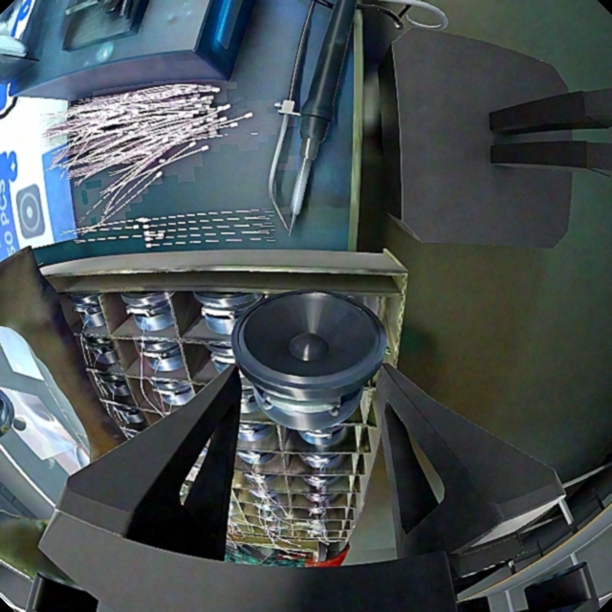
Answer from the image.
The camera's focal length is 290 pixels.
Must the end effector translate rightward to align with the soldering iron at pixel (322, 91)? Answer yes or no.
yes

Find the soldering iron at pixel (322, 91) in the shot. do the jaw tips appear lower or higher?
lower

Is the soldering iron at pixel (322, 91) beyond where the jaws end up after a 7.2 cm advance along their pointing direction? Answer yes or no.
yes

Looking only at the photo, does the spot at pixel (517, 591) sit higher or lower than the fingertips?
lower

